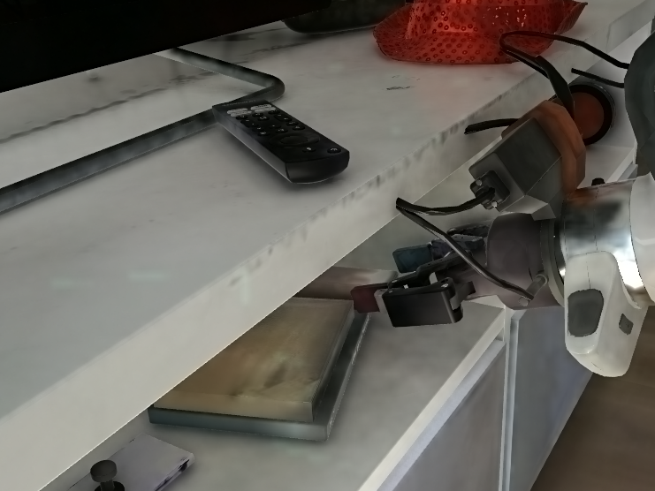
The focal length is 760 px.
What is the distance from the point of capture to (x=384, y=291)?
1.954 ft

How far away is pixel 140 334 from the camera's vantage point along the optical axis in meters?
0.282

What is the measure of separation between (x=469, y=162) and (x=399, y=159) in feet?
0.723

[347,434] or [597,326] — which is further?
[347,434]

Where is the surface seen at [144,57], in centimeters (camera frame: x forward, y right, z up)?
(80.9, -19.4, 19.8)

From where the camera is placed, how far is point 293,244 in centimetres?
36.3

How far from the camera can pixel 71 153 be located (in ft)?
1.638

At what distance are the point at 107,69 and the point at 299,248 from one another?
0.479 metres

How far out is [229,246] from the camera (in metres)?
0.347

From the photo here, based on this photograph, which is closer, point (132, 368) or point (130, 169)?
point (132, 368)

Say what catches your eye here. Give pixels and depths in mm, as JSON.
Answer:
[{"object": "red hat", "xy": [464, 5], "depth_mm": 692}, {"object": "black remote control", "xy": [259, 117], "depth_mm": 483}]

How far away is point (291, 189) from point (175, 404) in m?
0.217

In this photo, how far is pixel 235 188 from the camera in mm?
418

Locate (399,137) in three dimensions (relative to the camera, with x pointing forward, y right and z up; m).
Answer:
(0.488, 0.045, 0.069)

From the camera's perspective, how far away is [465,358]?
2.027 feet

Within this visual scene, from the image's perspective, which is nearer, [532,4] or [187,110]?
[187,110]

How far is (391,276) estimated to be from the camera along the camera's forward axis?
66.8 cm

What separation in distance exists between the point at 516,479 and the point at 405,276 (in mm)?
341
